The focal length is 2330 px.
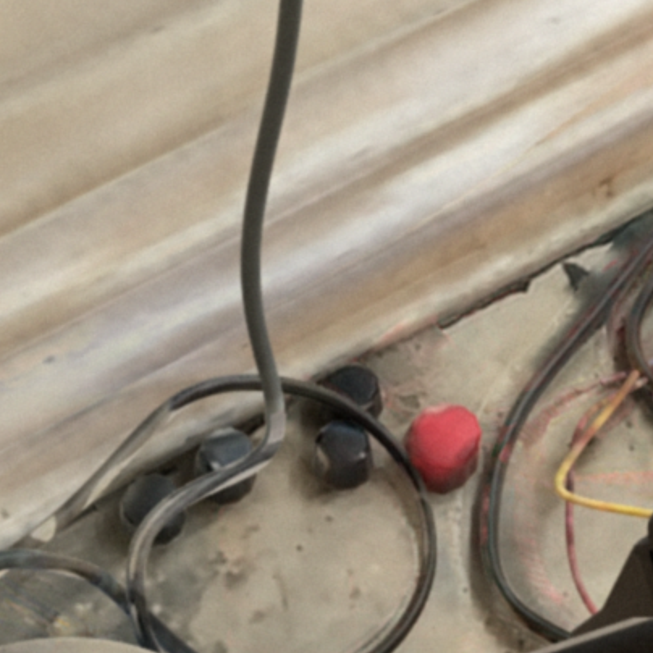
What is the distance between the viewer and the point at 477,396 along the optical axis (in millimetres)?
839

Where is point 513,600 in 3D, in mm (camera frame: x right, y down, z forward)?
(63, 93, 794)

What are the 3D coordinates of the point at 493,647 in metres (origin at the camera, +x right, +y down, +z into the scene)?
(0.057, 0.110, 0.800)

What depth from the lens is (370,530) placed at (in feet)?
2.681

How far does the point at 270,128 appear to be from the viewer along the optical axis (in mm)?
612

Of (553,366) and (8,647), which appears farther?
(553,366)

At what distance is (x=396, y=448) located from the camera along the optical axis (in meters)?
0.813

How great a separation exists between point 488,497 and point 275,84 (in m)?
0.258

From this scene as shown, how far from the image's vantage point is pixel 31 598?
805 mm

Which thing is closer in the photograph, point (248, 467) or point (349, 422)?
point (248, 467)

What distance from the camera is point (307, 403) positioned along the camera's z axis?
0.837 metres

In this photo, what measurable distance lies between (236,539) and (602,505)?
5.20 inches

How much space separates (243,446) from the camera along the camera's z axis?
0.808 metres

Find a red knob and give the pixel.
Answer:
[453, 435]

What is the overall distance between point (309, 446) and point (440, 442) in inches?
1.98

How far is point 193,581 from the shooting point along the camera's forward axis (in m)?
0.809

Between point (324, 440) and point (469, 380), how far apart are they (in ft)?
0.208
